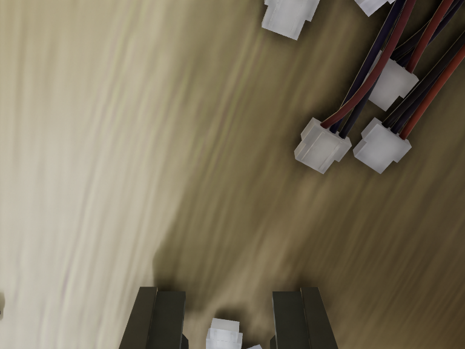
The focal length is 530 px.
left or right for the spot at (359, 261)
right
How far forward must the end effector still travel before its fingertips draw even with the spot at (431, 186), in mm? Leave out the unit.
9
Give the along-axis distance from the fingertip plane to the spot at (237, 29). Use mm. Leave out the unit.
9
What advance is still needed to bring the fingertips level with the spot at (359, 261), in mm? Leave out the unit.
9
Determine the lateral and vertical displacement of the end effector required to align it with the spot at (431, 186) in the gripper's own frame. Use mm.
50 right and 39 up
